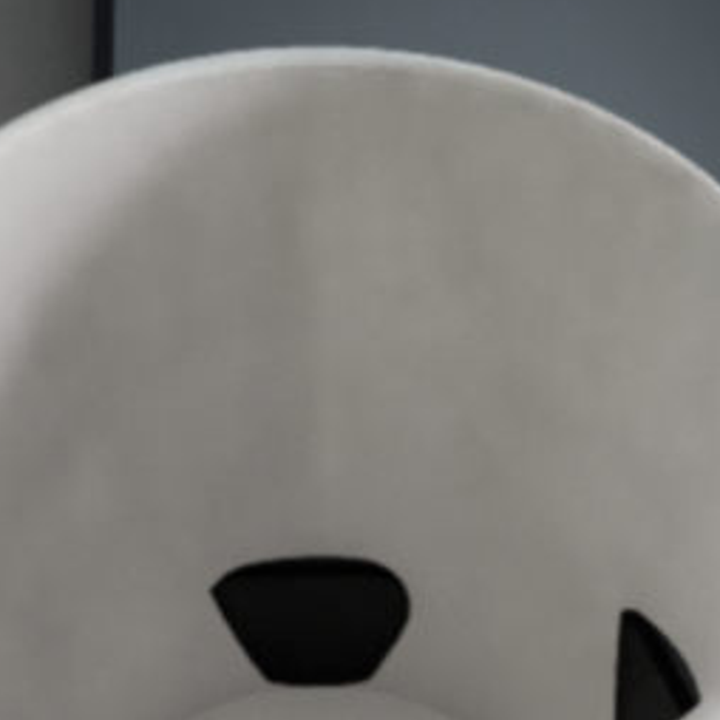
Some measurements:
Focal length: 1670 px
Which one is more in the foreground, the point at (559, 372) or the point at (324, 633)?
The point at (559, 372).
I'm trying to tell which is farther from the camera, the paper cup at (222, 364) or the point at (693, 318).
The paper cup at (222, 364).
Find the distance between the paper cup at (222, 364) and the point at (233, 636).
0.036 m.
